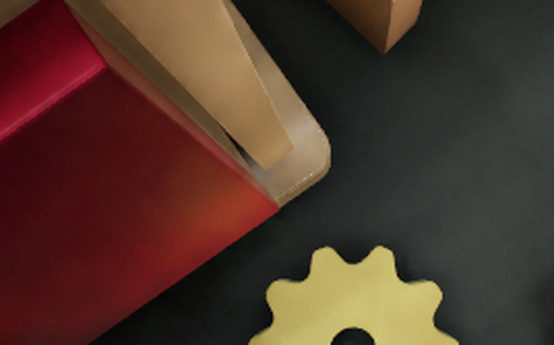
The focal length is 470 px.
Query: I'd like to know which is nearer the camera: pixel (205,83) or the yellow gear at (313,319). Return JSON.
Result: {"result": "pixel (205,83)"}
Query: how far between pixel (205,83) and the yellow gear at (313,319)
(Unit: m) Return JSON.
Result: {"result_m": 0.071}
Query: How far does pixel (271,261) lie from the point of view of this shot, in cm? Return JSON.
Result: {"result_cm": 12.9}
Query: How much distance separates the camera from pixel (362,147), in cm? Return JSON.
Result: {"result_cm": 13.1}
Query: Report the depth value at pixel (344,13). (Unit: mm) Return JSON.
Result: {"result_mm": 135}
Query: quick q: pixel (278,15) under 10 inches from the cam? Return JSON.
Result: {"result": true}
